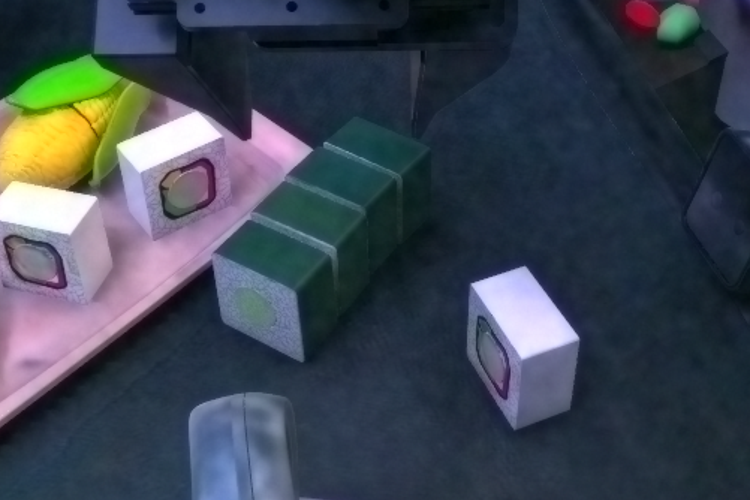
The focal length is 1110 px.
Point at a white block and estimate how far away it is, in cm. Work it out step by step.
Pixel: (71, 231)
Edge pixels: (37, 294), (58, 189)
Size in pixels = √((58 - 37)² + (294 - 189)²) = 107 px
Actual size ≈ 4.2 cm
Distance from the camera = focal length × actual size / size in pixels = 1110 × 4.2 / 107 = 43.6 cm
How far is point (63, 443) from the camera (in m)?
0.371
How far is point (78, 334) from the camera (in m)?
0.406
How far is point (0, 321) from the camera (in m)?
0.412
